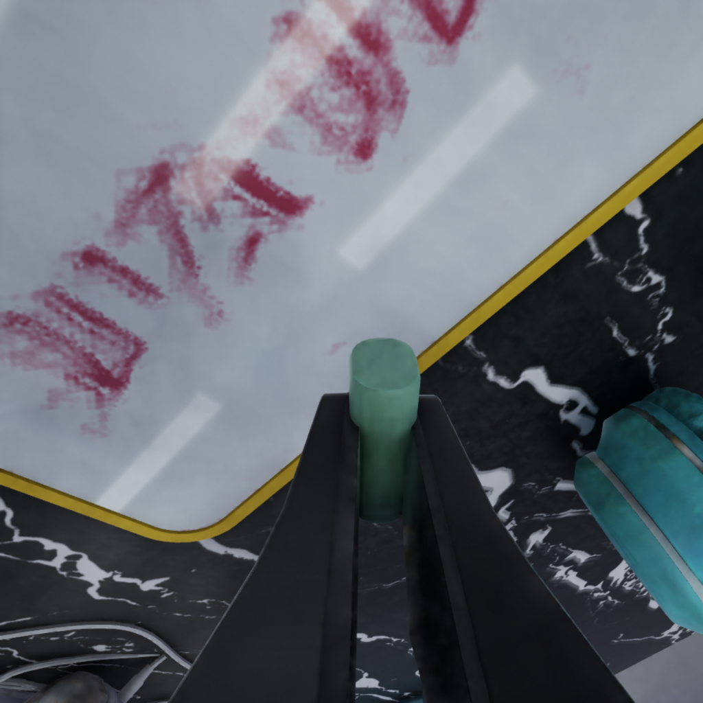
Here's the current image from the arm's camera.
Compute the distance between the fingertips and the white cable at column 165, row 649. Measure in mm.
230 mm
